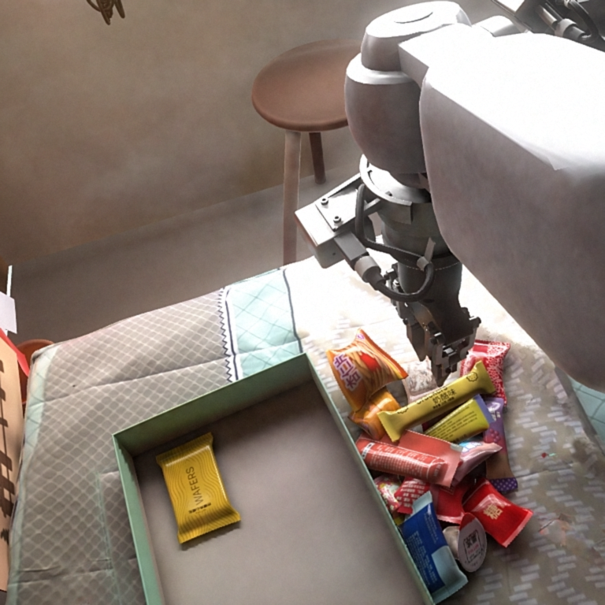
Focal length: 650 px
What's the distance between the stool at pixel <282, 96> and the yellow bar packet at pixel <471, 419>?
81.0 centimetres

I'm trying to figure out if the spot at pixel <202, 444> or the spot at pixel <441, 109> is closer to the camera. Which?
The spot at pixel <441, 109>

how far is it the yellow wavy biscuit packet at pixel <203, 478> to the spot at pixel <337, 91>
82.0 centimetres

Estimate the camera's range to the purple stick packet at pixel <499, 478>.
62.5 centimetres

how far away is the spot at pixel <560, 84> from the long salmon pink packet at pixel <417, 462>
44.3 centimetres

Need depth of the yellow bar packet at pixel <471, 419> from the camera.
65.3 centimetres

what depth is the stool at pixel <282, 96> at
124.7 centimetres

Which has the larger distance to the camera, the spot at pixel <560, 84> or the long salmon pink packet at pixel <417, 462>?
The long salmon pink packet at pixel <417, 462>

